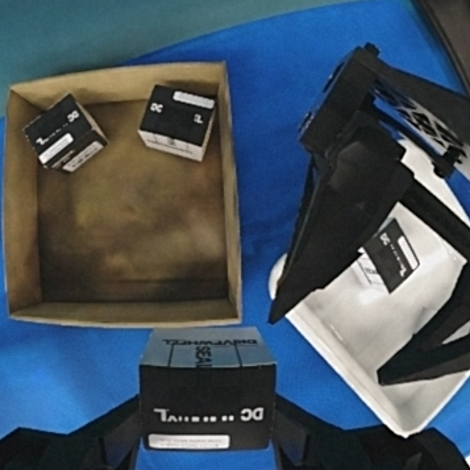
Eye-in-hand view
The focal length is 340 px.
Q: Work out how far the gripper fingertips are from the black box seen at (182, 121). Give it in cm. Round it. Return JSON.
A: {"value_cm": 22}
